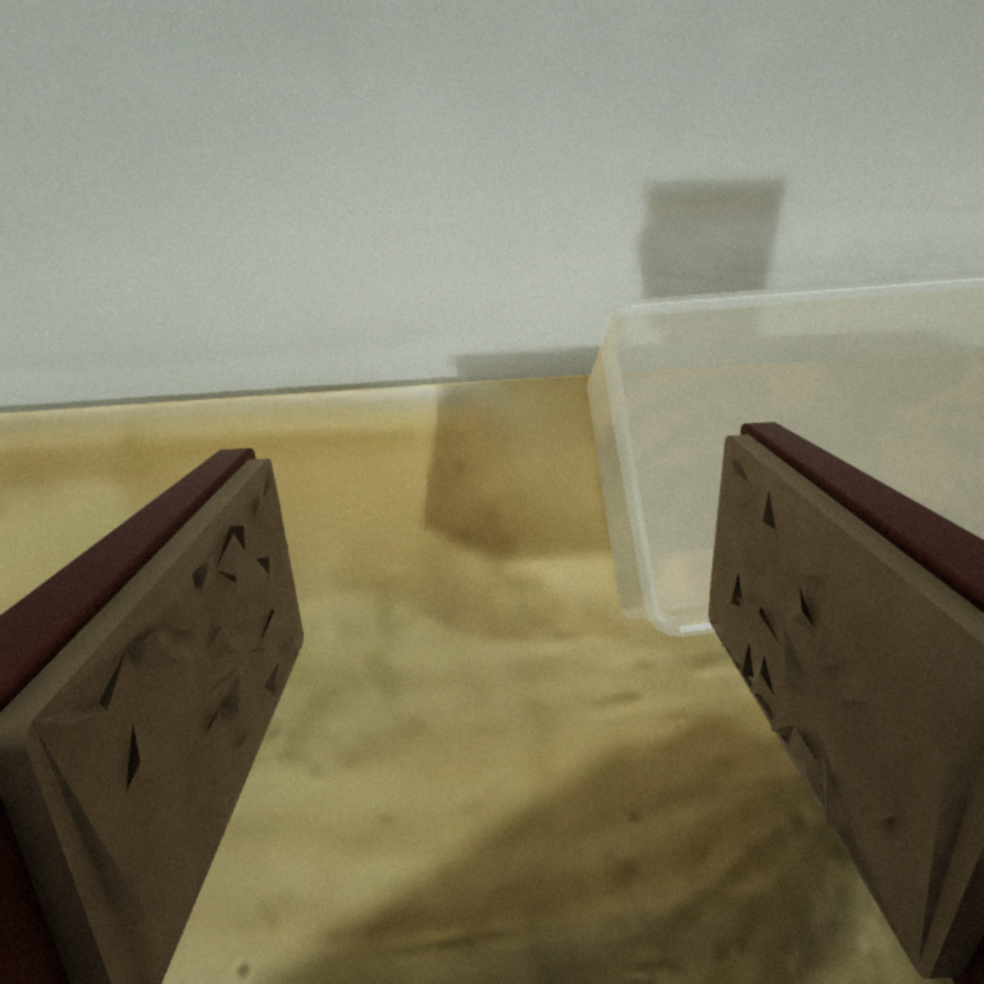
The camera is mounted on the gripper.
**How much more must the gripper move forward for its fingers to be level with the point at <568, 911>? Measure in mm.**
approximately 48 millimeters

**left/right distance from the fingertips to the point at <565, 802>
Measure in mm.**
right by 20 millimeters

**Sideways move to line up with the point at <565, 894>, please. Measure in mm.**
right by 19 millimeters

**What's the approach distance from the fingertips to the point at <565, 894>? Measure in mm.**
approximately 50 millimeters

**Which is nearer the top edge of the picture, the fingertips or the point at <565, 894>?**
the fingertips

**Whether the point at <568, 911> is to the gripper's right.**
yes

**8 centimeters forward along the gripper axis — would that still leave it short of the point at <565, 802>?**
no

